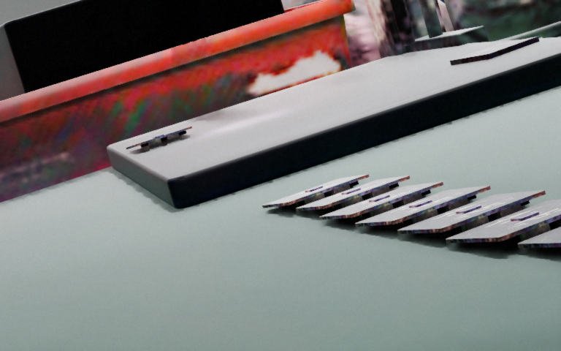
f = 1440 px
### By how much does the camera's distance to pixel (290, 15) exceed its distance to pixel (296, 189)? Use a full sentence.
Depth-wise, pixel (290, 15) exceeds pixel (296, 189) by 43.7cm.

### the depth at the circuit board at (460, 197)? Use a full sentence.
The image puts the circuit board at (460, 197) at a depth of 48.6cm.

### Compute the norm of the vector from the small square tile at (492, 49) to pixel (432, 108). Use a full sentence.
The small square tile at (492, 49) and pixel (432, 108) are 12.7cm apart.

### Taking depth into account, what's the distance between the circuit board at (460, 197) and pixel (367, 175)? Tell me briefly.
Straight-line distance, the circuit board at (460, 197) to pixel (367, 175): 11.8cm.

### Quick one: the small square tile at (492, 49) nearer the lens than pixel (432, 108)?
Nope.

### For pixel (513, 0) and pixel (444, 172), whose distance to the camera is larger? Use a full sentence.
Checking pixel (513, 0) against pixel (444, 172), the farther from the camera turns out to be pixel (513, 0).

